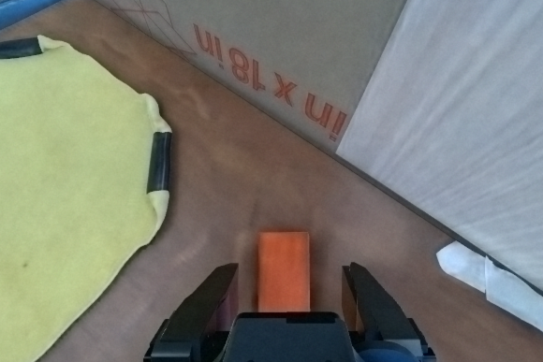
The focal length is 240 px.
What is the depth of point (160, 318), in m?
0.139
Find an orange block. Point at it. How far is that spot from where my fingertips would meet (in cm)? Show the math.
Where the fingertips would meet: pixel (289, 277), depth ≈ 12.7 cm
Orange block: pixel (285, 273), depth ≈ 13.4 cm
Forward = object depth - fingertip depth = 13.4 - 12.7 = 0.7 cm
Right of the fingertips ≈ -0.3 cm
Down from the fingertips ≈ 0.1 cm
Total distance = sqrt(forward^2 + right^2 + down^2) = sqrt(0.7^2 + (-0.3)^2 + 0.1^2) = 0.8 cm
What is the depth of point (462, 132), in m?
0.111
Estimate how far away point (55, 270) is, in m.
0.149
